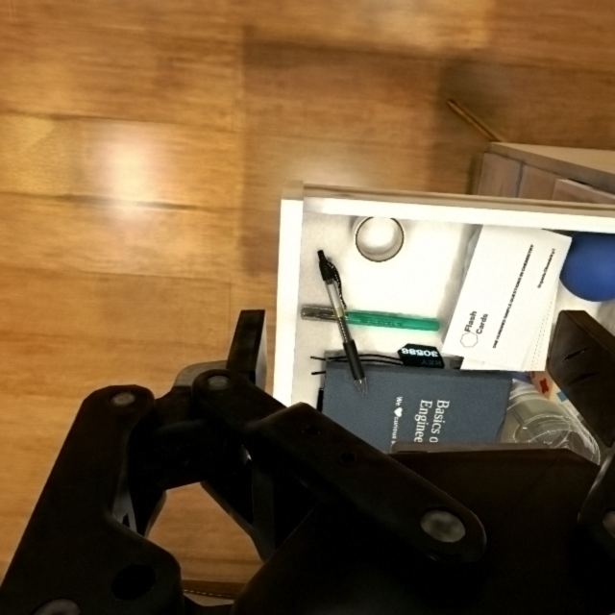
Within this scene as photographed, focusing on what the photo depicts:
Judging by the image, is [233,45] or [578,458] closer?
[578,458]

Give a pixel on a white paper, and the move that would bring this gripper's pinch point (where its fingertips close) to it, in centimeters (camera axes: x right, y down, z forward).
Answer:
(523, 255), offset (15.4, -4.8, 28.6)

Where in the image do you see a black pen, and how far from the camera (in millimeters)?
(349, 345), 497 millimeters

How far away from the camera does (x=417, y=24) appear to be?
861mm

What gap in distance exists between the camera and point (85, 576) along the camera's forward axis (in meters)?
0.071

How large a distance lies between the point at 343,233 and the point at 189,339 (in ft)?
2.108

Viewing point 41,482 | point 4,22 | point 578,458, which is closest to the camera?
point 578,458

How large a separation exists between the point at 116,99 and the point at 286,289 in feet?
2.174

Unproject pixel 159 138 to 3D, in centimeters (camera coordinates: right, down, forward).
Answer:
(-25.4, -28.9, 92.2)

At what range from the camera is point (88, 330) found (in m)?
1.051

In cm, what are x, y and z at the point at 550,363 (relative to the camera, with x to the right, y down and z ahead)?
(7.3, 1.7, 16.1)

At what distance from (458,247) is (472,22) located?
0.556 meters

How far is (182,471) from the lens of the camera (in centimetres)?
11.3

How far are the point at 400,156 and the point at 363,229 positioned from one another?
1.637 ft

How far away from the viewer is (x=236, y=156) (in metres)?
0.933

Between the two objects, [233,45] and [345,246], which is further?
[233,45]

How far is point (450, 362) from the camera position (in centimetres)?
53.5

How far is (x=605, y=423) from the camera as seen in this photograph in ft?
0.432

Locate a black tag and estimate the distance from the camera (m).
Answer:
(419, 354), 0.531 m

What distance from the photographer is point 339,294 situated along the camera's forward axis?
49.3 centimetres
